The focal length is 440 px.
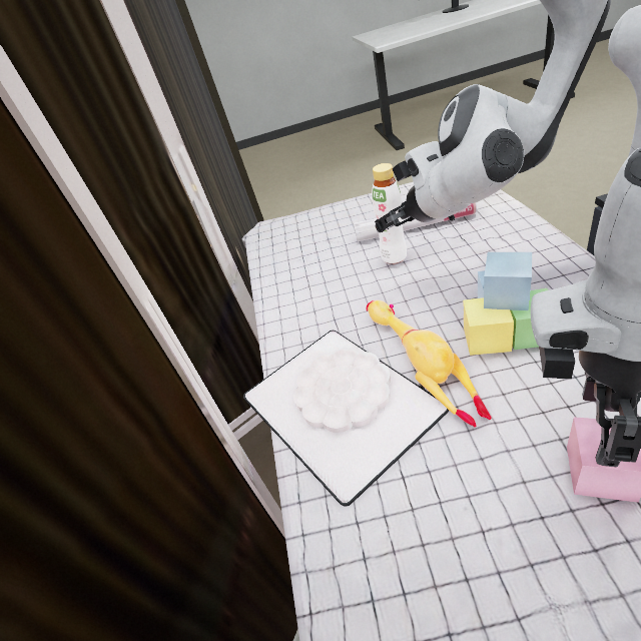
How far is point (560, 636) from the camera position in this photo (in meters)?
0.462

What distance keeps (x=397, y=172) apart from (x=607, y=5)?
0.353 metres

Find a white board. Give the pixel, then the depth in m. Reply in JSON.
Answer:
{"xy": [372, 455], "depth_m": 0.672}

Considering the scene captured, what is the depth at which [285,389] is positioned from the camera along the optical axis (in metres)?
0.815

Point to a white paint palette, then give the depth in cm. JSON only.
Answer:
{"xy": [364, 382], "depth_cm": 77.5}

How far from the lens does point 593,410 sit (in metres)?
0.648

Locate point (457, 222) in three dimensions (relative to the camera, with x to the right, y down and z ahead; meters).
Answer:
(0.350, -0.250, 1.117)

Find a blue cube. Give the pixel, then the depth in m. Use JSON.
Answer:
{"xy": [504, 292], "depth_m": 0.723}

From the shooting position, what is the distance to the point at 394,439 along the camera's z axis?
68.4 centimetres

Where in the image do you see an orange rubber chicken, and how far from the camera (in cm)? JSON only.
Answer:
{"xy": [434, 363], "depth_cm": 71.4}

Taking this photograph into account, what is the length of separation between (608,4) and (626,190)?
1.484 feet

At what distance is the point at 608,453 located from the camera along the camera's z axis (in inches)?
17.50

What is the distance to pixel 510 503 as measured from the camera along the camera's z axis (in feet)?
1.891

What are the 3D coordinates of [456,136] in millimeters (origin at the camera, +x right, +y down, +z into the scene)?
(204, -276, 654)

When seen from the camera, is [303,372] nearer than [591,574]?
No

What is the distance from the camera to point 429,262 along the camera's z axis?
1.016 m

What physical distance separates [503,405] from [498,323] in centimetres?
13.5

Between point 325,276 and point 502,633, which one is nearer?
point 502,633

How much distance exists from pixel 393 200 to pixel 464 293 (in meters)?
0.247

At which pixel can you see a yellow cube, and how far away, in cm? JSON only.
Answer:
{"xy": [483, 324], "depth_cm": 73.2}

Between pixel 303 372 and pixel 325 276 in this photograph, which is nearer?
pixel 303 372

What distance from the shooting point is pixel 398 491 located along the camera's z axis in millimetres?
625
